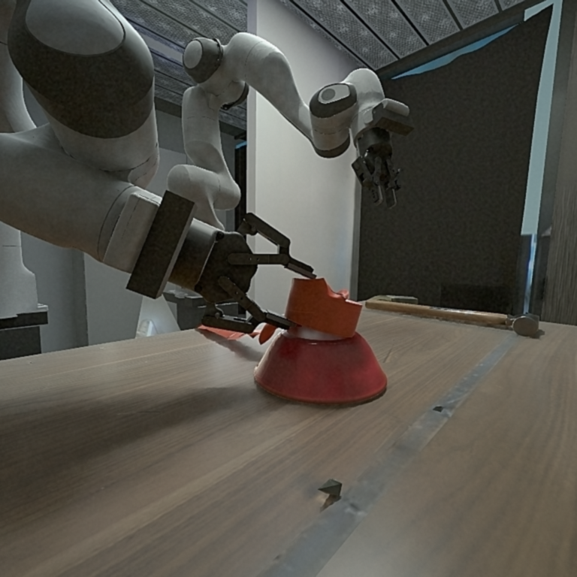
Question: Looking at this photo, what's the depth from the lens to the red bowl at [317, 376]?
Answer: Roughly 31.3 centimeters.

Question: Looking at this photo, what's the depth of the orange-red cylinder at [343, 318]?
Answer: Roughly 33.5 centimeters.

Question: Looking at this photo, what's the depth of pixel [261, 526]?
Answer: Roughly 16.7 centimeters.

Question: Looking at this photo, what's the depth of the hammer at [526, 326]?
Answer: Roughly 59.7 centimeters.

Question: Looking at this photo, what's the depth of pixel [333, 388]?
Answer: Roughly 30.9 centimeters.

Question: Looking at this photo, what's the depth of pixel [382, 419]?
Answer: Roughly 28.1 centimeters.

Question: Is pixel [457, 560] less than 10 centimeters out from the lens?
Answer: Nope.

